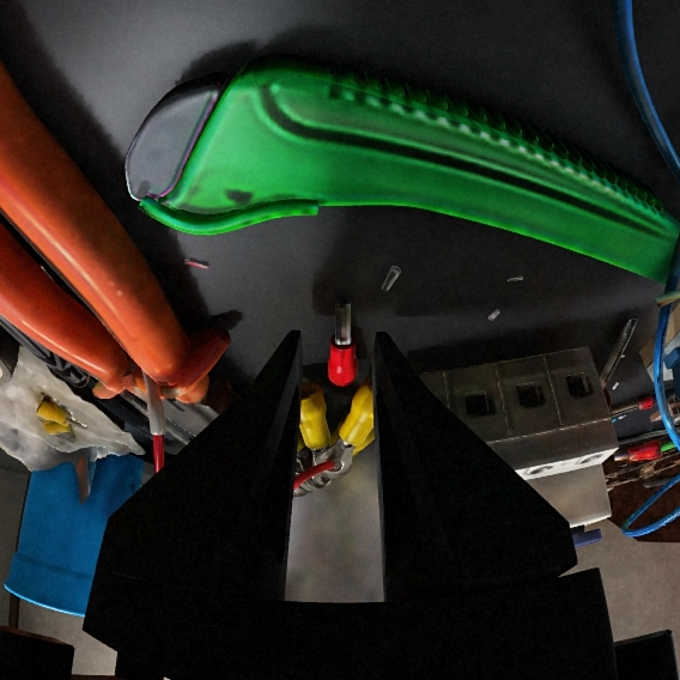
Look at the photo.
**Question:** For my depth test, please say which of point column 569, row 352 and the orange pliers at column 93, row 252 is the farther object.
Options: point column 569, row 352 | the orange pliers at column 93, row 252
**Answer:** point column 569, row 352

**Question:** Kindly provide the distance between point column 490, row 331 and point column 14, row 333.
Options: 360 mm | 85 mm | 174 mm
**Answer:** 174 mm

**Question:** Work out how much farther point column 34, row 481 lies from the camera than the green utility knife at column 381, row 135 does.
Options: 235 mm | 142 mm | 390 mm | 646 mm
**Answer:** 142 mm

**Question:** what's the real distance the green utility knife at column 381, row 135 to the orange pliers at column 93, row 252
Options: 34 mm | 18 mm | 65 mm
**Answer:** 65 mm

**Question:** What's the z-distance of point column 14, row 333 from the camera?
Options: 107 mm | 218 mm | 53 mm
**Answer:** 107 mm

